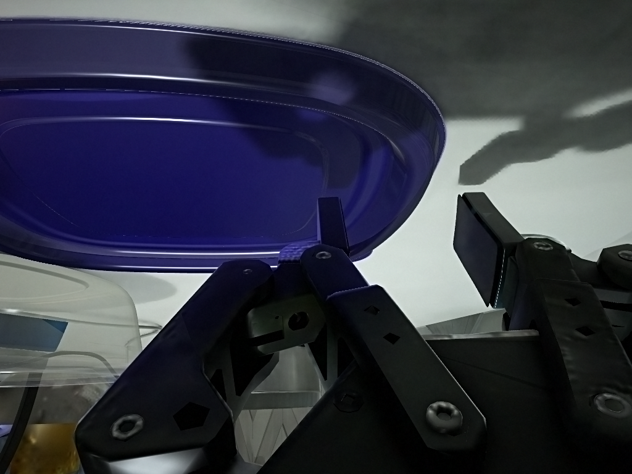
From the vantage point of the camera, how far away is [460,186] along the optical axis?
187 millimetres

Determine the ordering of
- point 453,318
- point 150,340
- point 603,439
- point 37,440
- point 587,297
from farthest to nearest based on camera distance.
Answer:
point 37,440
point 150,340
point 453,318
point 587,297
point 603,439

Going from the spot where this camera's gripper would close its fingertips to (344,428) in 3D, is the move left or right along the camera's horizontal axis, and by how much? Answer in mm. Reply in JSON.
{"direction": "left", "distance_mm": 23}

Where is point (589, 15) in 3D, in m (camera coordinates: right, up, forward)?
(0.056, 0.046, 0.104)

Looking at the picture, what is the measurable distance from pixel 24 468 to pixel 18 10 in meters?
0.99

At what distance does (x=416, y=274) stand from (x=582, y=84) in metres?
0.20

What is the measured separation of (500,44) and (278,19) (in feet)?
0.16

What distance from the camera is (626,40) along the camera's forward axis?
112 mm

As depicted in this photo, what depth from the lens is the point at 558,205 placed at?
0.21 meters

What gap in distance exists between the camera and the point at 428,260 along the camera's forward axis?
0.28 m

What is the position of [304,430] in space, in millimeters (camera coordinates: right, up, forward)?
(-2, -31, 80)

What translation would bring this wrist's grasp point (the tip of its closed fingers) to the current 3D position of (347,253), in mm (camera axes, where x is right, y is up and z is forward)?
(-19, -11, -38)

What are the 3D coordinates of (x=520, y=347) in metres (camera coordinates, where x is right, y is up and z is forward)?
(0.039, -0.021, 0.096)

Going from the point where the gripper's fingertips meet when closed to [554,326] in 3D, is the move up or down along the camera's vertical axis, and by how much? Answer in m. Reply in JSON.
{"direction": "down", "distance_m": 0.022}

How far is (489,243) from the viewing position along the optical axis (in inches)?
5.48

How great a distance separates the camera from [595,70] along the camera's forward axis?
0.12m

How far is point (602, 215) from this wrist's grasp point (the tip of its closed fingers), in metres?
0.11

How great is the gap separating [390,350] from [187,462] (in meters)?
0.04

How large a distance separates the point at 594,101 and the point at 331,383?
0.333ft

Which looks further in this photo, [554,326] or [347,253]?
[347,253]

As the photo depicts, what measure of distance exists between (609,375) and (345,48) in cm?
8.1

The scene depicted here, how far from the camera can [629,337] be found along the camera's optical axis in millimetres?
125

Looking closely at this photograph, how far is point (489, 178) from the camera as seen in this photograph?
0.18 metres

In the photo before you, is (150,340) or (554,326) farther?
(150,340)

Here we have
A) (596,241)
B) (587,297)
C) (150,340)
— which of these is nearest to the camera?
(587,297)

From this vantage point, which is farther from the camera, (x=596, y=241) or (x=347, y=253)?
(x=596, y=241)

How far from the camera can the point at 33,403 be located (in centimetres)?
68.9
